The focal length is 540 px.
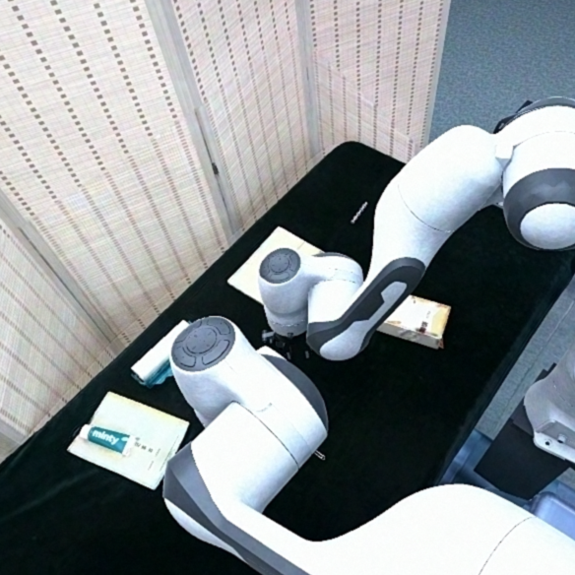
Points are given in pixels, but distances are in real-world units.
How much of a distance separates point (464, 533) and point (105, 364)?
5.291 feet

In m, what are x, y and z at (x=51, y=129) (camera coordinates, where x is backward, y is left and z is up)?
(-1.213, 0.531, 0.356)

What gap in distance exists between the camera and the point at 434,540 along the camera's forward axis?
1.182ft

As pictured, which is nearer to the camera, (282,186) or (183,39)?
(183,39)

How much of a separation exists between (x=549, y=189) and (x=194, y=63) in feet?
3.079

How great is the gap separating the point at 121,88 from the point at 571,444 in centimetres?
118.8

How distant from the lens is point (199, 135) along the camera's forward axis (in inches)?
53.66

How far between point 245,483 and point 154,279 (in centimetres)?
129.0

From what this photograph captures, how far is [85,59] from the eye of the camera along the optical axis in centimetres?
112.4

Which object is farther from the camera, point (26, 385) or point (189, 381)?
point (26, 385)

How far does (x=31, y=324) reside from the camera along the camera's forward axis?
1.355 meters

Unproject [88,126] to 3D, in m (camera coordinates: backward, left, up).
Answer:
(-1.239, 0.459, 0.371)

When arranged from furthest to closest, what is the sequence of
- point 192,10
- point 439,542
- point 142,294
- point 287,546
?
point 142,294 → point 192,10 → point 287,546 → point 439,542

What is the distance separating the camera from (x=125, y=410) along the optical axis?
1.184m

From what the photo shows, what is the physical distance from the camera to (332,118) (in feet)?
6.213

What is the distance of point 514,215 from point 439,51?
1479mm

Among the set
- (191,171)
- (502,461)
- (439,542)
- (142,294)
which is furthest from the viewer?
(142,294)

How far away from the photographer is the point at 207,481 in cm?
48.7

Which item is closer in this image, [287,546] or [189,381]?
[287,546]

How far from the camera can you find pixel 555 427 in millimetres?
1005

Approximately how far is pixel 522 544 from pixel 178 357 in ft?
1.100

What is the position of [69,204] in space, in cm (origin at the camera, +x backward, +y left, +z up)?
(-138.1, 55.8, 21.3)

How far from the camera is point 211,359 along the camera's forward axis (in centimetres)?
52.3
